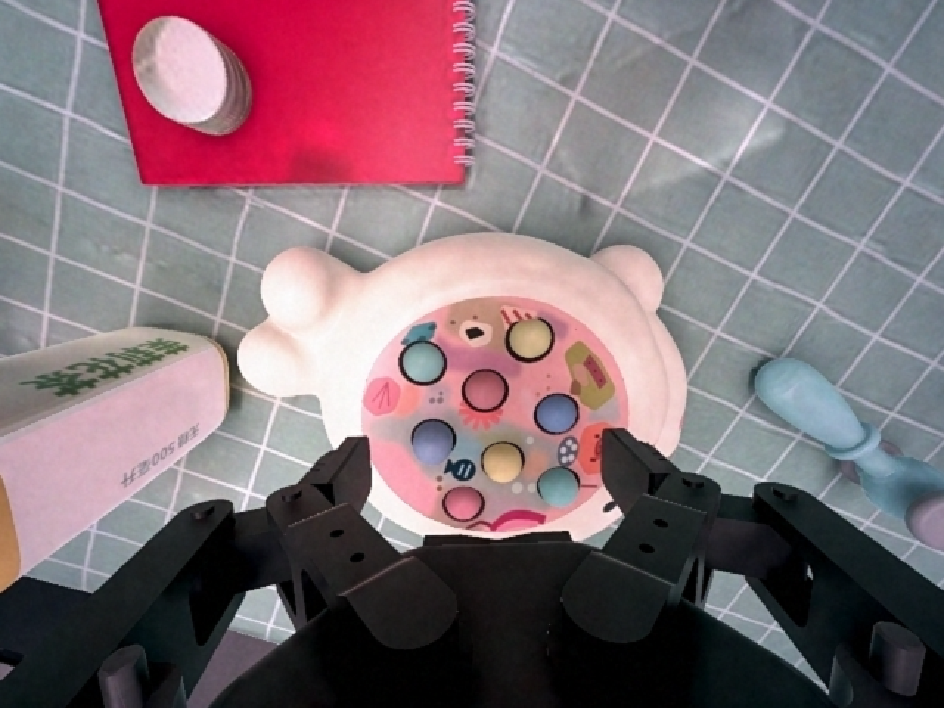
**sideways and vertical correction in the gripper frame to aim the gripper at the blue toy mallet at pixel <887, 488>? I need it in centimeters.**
Right 24.0 centimeters, down 5.6 centimeters.

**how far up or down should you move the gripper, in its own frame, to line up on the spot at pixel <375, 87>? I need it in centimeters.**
Up 15.8 centimeters.

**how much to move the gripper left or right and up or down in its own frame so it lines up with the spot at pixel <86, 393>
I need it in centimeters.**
Left 15.6 centimeters, up 2.1 centimeters.

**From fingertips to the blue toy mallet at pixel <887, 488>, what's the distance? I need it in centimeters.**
Approx. 25.6 centimeters.

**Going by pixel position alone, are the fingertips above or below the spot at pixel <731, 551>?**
Above.

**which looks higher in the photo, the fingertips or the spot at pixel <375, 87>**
The spot at pixel <375, 87>.

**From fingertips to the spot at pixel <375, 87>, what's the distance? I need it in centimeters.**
Approx. 18.0 centimeters.

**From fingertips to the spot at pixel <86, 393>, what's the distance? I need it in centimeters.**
Approx. 15.7 centimeters.

